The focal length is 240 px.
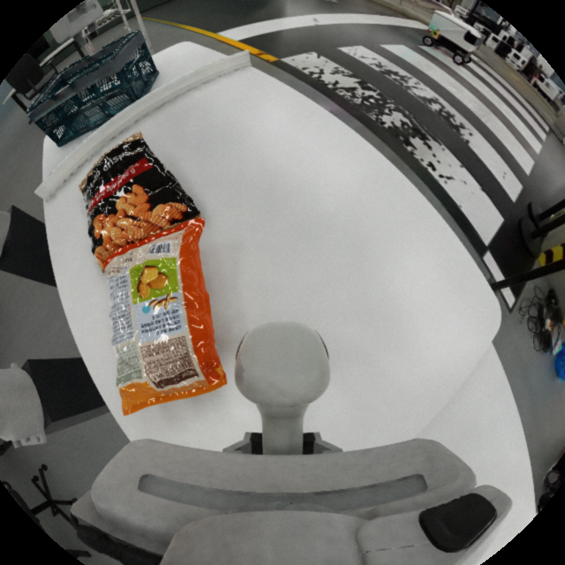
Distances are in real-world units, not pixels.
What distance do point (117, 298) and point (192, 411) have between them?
0.169m

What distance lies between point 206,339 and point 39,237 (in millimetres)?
751

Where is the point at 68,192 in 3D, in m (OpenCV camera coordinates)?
(-0.461, -0.195, 0.337)

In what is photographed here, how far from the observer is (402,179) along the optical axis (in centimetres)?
33.1

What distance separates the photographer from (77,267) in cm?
30.1

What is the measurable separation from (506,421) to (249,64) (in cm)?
100.4

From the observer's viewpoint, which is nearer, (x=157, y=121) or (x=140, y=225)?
(x=140, y=225)

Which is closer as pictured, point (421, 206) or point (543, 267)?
point (421, 206)

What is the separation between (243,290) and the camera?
0.294 meters

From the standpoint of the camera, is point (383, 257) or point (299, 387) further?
point (383, 257)

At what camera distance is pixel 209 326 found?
241mm

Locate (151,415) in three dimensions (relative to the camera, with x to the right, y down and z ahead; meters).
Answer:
(-0.181, 0.183, 0.257)

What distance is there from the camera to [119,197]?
26.7 cm

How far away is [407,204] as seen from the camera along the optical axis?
321mm

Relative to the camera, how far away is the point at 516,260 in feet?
3.608

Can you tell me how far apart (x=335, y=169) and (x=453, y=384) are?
371 mm

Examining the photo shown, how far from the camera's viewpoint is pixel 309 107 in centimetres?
36.6

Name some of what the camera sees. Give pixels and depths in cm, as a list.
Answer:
- orange snack bag (171, 293): 22.4 cm
- light grey scanner (291, 350): 15.1 cm
- dark blue crate (108, 107): 33.8 cm
- white divider strip (47, 189): 31.6 cm
